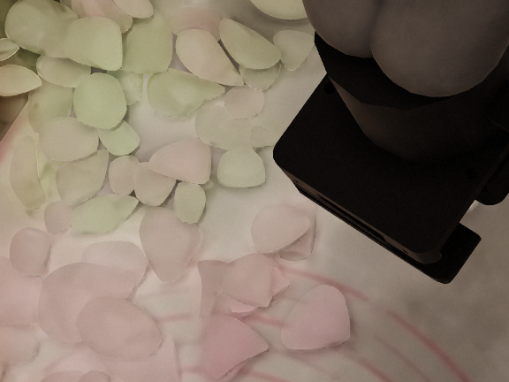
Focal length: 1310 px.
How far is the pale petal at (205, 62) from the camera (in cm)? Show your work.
True size ≈ 1.9 cm
Opposite edges: (191, 72), (223, 51)
Size in pixels = √((223 − 191)² + (72 − 51)²) = 38 px
Distance from the camera = focal length × true size / size in pixels = 1310 × 1.9 / 38 = 65.5 cm
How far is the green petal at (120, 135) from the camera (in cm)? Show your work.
True size ≈ 1.6 cm
Opposite edges: (104, 146), (132, 128)
Size in pixels = √((132 − 104)² + (146 − 128)²) = 33 px
Distance from the camera = focal length × true size / size in pixels = 1310 × 1.6 / 33 = 63.5 cm
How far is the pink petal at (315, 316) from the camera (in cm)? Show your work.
True size ≈ 2.8 cm
Opposite edges: (315, 287), (315, 349)
Size in pixels = 349 − 287 = 62 px
Distance from the camera = focal length × true size / size in pixels = 1310 × 2.8 / 62 = 59.2 cm
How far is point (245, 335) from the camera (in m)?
0.595
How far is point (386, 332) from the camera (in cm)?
58.7
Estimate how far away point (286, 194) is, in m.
0.611
